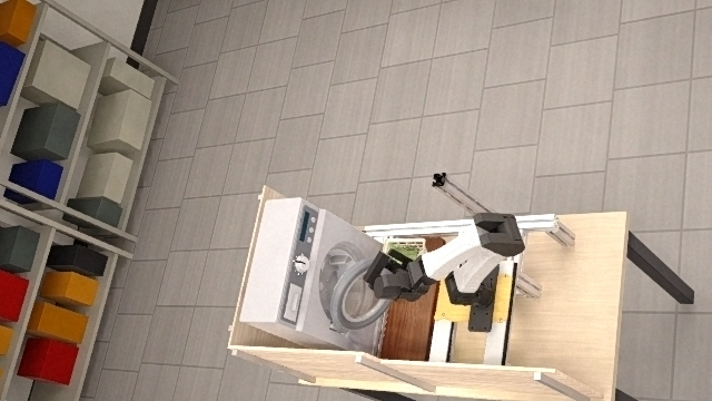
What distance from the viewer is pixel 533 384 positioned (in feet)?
8.017

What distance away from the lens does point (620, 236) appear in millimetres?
2601

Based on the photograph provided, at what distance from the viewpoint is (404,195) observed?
4.078 meters

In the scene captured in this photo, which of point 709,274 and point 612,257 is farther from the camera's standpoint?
point 709,274

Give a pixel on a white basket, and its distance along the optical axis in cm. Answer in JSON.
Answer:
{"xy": [386, 242], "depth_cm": 284.7}

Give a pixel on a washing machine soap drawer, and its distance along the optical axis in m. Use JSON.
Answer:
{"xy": [293, 305], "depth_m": 2.505}

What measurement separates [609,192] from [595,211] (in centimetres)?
8.8

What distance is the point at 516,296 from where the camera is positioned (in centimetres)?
270.9

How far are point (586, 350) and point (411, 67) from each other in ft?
6.998

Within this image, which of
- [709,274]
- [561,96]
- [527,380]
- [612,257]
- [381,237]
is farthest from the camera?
[561,96]

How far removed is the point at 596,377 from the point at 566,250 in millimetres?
393

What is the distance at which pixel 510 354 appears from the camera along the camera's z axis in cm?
267.0

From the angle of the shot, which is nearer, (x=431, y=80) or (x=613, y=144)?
(x=613, y=144)

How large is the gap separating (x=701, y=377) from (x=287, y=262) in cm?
149.6

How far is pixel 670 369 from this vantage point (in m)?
3.095

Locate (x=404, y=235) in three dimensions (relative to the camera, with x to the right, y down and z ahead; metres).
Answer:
(0.153, 0.111, 2.866)

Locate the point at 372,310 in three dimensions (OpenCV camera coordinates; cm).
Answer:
(4.8, 32.6, 269.5)

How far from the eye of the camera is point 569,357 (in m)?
2.558

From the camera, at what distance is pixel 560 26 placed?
3.910 metres
